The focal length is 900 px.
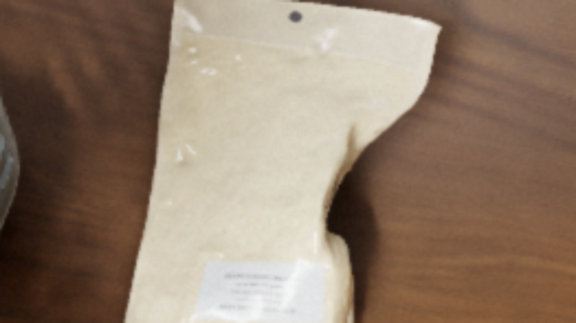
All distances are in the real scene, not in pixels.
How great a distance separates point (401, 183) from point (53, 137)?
0.204 metres

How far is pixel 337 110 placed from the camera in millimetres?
486

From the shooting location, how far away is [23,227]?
510mm

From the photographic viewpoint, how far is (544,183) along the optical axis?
523mm

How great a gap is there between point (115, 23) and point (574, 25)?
0.937 ft

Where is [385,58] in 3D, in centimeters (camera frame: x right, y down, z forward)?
(5.4, -5.7, 49.9)

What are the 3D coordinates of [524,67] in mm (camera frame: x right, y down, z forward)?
(145, -58, 551)

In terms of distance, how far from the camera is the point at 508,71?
0.550m

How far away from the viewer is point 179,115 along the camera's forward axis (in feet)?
1.682

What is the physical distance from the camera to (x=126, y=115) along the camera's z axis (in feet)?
1.761

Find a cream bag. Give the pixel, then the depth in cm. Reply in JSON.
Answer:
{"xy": [205, 273], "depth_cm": 47.0}

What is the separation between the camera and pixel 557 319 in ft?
1.616

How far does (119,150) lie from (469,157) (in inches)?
8.04

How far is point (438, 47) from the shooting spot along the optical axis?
556mm

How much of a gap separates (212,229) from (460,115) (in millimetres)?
167
